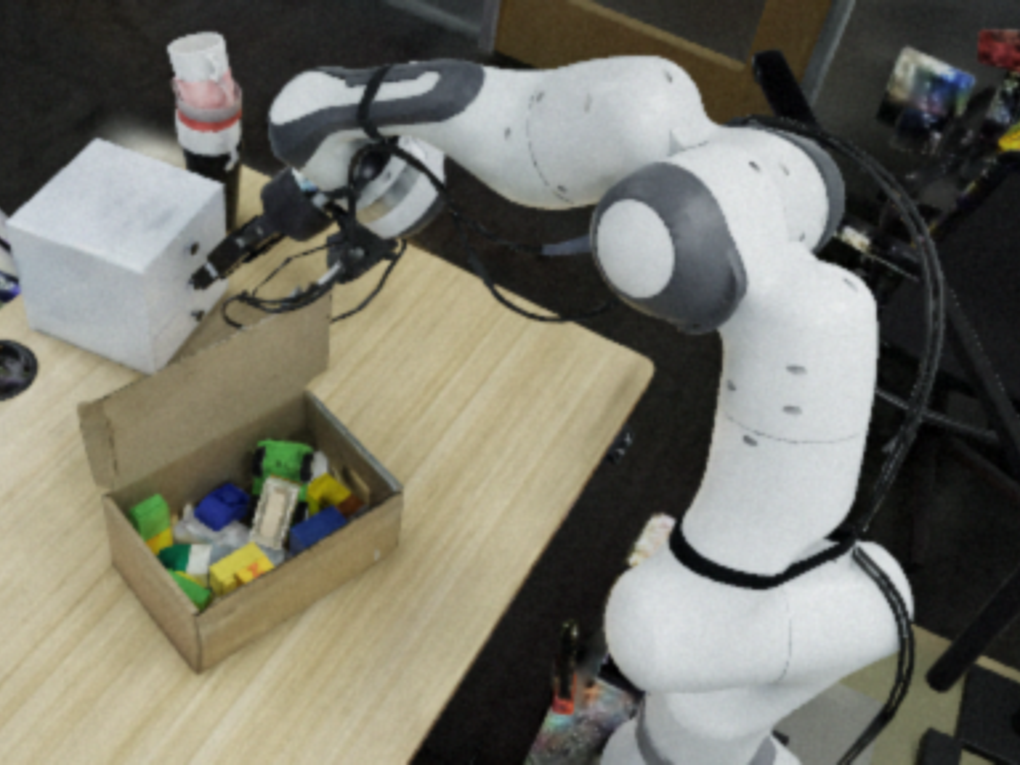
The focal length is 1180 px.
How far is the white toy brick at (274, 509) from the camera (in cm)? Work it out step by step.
True size ~ 7.1 cm
Endpoints: (265, 545), (284, 478)
Size in pixels = sqrt((284 - 265)**2 + (545 - 478)**2) = 70 px
Distance = focal length * true size / size in pixels = 1180 * 7.1 / 70 = 119.7 cm
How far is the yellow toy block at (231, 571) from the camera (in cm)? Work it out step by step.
True size ~ 5.4 cm
Endpoints: (209, 584), (262, 554)
Size in pixels = sqrt((262 - 209)**2 + (584 - 554)**2) = 61 px
Distance = focal length * true size / size in pixels = 1180 * 5.4 / 61 = 104.5 cm
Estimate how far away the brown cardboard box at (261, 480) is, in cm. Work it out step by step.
True size ~ 25.6 cm
Endpoints: (109, 552), (355, 437)
Size in pixels = sqrt((355 - 109)**2 + (552 - 437)**2) = 272 px
Distance = focal length * true size / size in pixels = 1180 * 25.6 / 272 = 111.1 cm
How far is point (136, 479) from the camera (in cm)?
110.9
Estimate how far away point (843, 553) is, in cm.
92.0
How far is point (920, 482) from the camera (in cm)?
247.3
